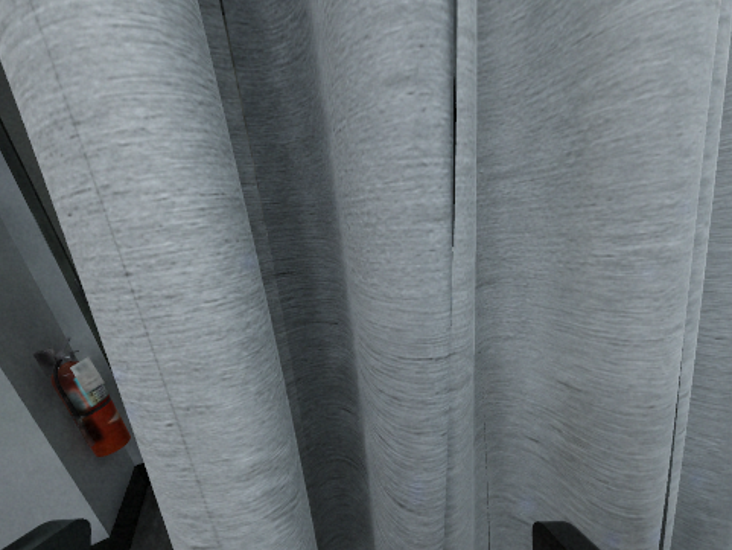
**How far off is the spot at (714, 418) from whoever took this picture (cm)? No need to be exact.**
31cm

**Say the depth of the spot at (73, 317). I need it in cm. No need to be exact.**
126cm

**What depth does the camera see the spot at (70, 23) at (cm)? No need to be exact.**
11cm

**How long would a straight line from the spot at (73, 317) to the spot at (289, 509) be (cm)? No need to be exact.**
168cm

